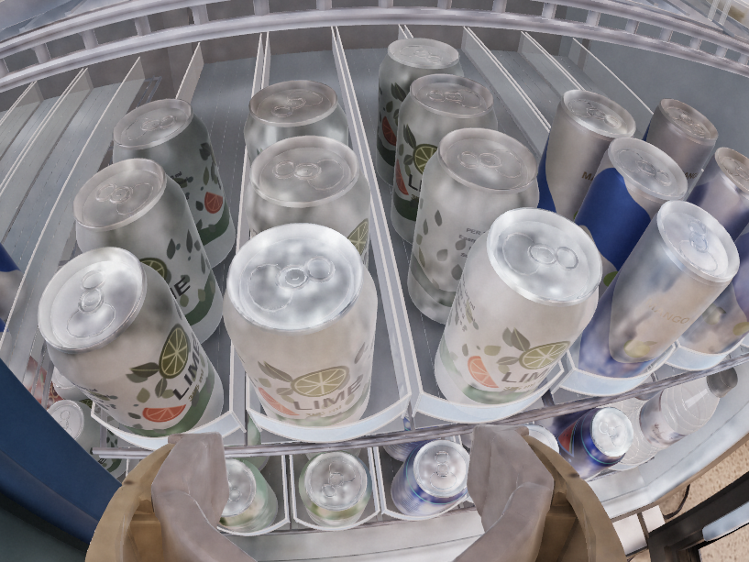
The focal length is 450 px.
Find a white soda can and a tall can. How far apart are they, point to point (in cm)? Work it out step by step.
White soda can: pixel (292, 311), depth ≈ 16.6 cm
Tall can: pixel (663, 292), depth ≈ 17.6 cm
Offset across the image ≈ 17.3 cm
Depth offset = 17.6 - 16.6 = 1.0 cm
Total distance = √(offset across the image² + depth offset²) = √(17.3² + 1.0²) = 17.3 cm
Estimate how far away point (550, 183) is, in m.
0.267
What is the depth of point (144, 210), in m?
0.197
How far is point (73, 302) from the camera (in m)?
0.170
